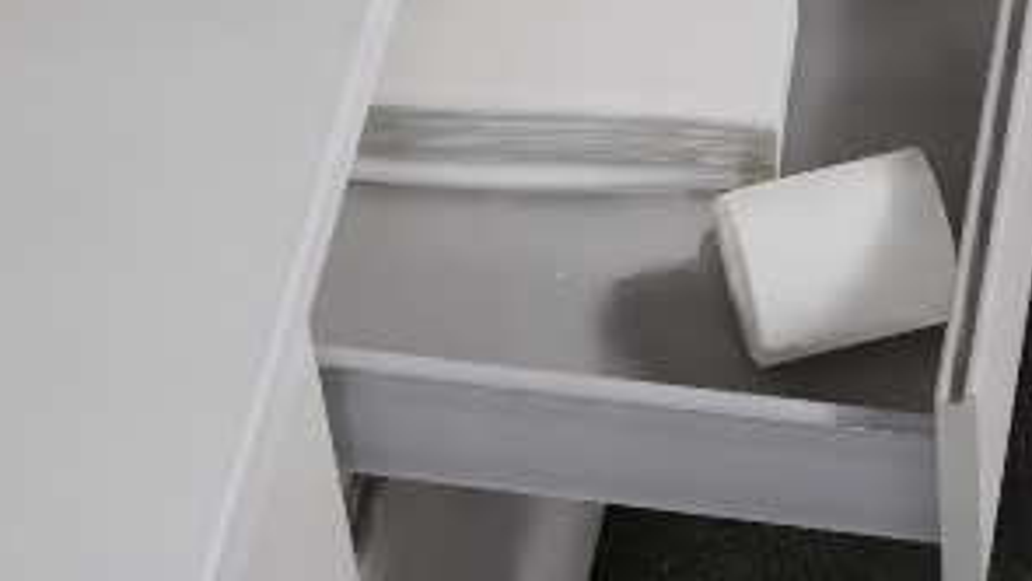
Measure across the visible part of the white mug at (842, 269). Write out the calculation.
Real size: about 8.0 cm
Edges: (818, 172), (860, 342)
Apparent size = sqrt((860 - 818)^2 + (342 - 172)^2) = 175 px
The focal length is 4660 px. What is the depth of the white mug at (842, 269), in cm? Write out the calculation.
Depth = focal length * real size / apparent size = 4660 * 8.0 / 175 = 213.0 cm
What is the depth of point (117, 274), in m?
1.971
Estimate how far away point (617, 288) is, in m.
2.193
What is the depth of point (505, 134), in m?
2.224
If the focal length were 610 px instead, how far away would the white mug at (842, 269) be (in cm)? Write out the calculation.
Depth = focal length * real size / apparent size = 610 * 8.0 / 175 = 27.9 cm
